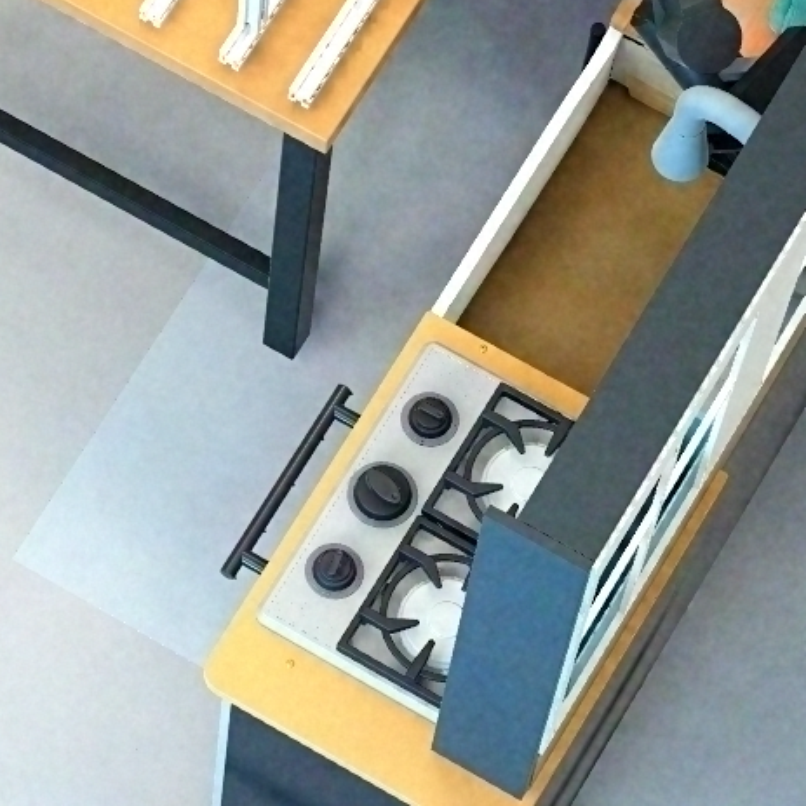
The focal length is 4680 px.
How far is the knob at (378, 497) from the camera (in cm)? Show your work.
Physical span: about 4.7 cm
Opposite edges: (363, 513), (402, 473)
Span in the image = sqrt((402 - 363)^2 + (513 - 473)^2) = 56 px
Depth = focal length * physical span / span in the image = 4680 * 4.7 / 56 = 392.8 cm
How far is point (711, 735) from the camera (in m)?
4.375
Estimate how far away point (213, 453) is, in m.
4.483
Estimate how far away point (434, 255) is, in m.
4.572
